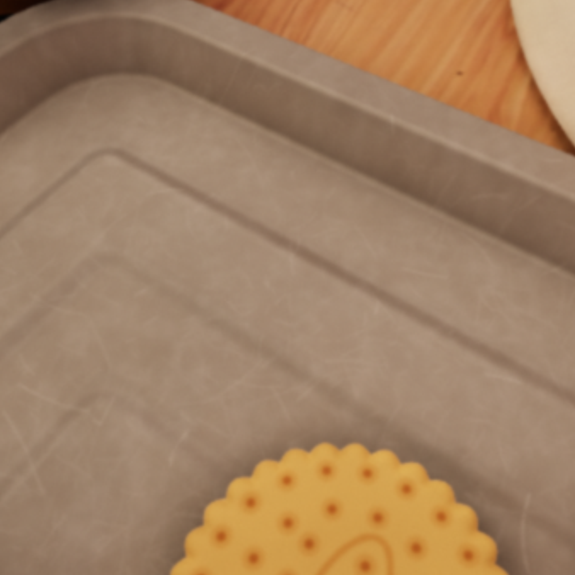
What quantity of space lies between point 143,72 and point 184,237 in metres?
0.057

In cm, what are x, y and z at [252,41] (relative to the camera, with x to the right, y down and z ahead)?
(-0.8, -5.8, 13.8)

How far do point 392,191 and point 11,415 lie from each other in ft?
0.290

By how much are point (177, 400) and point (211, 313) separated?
18 mm

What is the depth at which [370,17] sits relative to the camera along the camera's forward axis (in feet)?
0.525

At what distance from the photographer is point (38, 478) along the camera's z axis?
0.092 metres

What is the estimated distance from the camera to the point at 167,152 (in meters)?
0.135

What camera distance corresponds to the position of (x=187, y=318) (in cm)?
10.8

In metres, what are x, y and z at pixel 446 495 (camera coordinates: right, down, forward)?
(0.023, 0.030, 0.073)

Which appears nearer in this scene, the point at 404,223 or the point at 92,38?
the point at 404,223

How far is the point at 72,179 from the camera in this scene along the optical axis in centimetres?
13.1

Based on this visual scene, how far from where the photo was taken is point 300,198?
123 mm

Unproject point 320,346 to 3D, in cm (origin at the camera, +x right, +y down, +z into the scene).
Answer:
(0.6, 1.1, 10.1)

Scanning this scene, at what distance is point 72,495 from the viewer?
0.090 metres

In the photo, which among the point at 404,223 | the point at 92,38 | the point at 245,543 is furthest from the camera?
the point at 92,38

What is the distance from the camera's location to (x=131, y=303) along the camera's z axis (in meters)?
0.112

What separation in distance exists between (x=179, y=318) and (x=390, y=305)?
0.041 meters

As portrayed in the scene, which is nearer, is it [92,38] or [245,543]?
[245,543]

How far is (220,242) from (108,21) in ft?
0.238

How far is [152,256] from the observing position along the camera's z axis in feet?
0.382

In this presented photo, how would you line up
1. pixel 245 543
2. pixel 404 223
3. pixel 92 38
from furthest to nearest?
1. pixel 92 38
2. pixel 404 223
3. pixel 245 543

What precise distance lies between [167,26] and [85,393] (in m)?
0.095
